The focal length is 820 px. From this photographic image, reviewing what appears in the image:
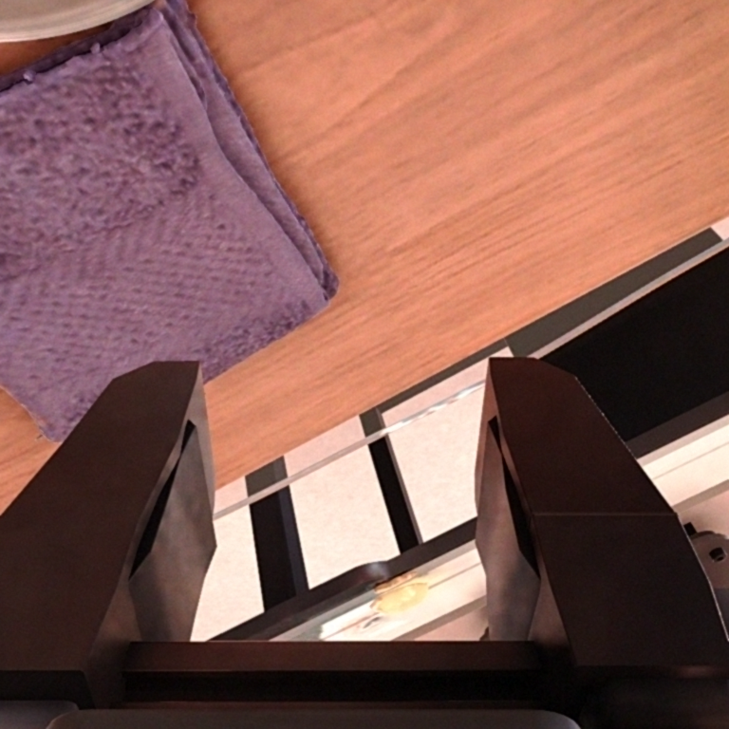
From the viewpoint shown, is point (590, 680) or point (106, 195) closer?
point (590, 680)

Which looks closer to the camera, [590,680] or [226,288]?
[590,680]

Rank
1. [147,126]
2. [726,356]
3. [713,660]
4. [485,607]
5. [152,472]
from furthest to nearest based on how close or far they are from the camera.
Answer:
[726,356], [485,607], [147,126], [152,472], [713,660]

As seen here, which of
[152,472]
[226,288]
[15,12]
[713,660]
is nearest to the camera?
[713,660]

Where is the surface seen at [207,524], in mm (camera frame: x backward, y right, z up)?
(-107, -20, -21)

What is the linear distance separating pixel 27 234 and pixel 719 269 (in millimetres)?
496

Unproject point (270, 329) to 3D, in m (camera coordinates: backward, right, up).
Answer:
(-0.235, -0.027, 0.010)

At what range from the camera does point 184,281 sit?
0.220 meters

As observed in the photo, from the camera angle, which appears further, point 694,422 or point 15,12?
point 694,422

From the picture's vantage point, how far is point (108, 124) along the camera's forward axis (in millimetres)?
187

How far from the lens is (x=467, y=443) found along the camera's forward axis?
1448 millimetres

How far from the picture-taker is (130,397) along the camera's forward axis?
0.332ft

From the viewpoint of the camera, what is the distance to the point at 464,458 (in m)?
1.474

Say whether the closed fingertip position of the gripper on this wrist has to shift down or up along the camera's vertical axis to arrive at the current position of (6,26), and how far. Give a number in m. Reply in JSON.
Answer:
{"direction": "up", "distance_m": 0.067}

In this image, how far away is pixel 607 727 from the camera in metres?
0.068

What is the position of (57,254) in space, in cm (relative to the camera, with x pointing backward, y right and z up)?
(-20.7, -7.7, 2.8)

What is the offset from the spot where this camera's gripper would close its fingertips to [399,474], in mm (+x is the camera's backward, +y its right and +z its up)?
(-889, 45, -126)

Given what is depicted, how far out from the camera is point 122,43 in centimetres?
17.5

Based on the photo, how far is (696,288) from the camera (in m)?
0.576

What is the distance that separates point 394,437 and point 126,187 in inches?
47.75

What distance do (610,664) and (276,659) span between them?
3.1 centimetres

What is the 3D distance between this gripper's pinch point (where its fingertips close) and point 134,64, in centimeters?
10.9

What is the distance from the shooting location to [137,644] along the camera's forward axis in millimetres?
81

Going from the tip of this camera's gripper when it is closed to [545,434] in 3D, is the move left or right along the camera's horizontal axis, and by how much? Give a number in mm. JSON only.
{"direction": "right", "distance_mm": 23}

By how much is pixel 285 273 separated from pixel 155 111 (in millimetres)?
56

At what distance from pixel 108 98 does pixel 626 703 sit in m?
0.164

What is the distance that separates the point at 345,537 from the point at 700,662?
151.7 cm
